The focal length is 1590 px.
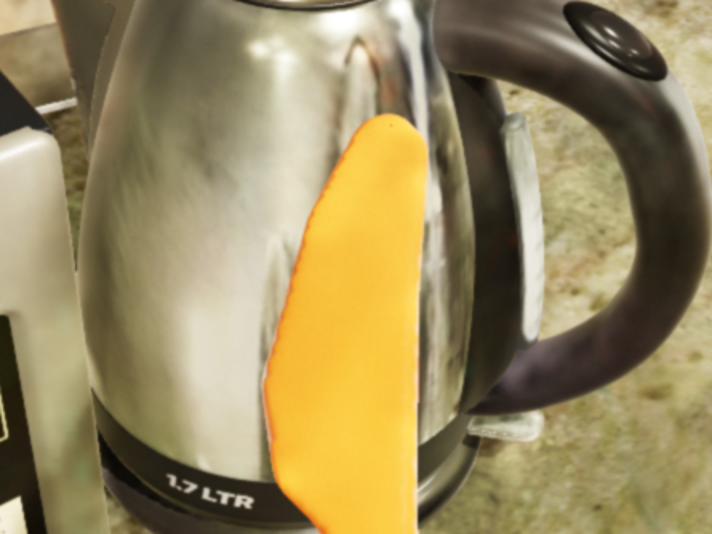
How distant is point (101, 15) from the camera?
1.660 feet

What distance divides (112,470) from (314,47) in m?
0.21

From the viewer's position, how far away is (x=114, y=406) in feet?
1.84

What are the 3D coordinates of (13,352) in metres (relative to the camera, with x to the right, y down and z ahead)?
(-0.065, 0.016, 0.301)

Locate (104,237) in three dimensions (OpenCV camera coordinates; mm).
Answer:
(-83, -10, 525)

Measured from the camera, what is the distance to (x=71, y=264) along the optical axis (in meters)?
0.29

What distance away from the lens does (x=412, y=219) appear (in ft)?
0.79

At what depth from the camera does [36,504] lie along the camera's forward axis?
332mm

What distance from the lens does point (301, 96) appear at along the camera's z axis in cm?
46.4

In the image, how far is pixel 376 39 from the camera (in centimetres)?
46.3

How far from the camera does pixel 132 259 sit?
51.4cm

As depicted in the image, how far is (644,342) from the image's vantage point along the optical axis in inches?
20.99

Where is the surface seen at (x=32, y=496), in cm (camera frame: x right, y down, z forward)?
(-6.8, 4.8, 33.0)
